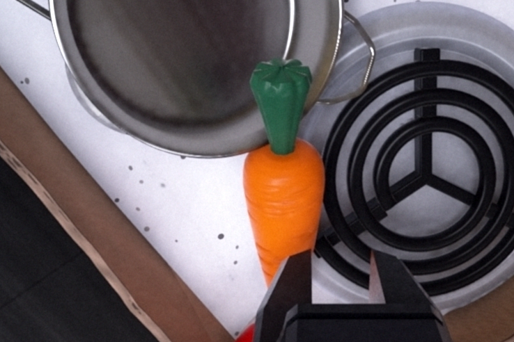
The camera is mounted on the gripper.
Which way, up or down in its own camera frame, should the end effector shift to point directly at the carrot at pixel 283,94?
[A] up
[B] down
[A]
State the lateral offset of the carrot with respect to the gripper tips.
left by 17 mm
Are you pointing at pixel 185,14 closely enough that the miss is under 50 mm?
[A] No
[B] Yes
[A]
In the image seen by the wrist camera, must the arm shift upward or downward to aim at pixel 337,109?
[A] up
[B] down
[A]
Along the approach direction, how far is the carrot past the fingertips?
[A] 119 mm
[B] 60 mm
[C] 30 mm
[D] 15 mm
[D]
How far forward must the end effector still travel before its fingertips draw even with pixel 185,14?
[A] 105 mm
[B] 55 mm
[B]
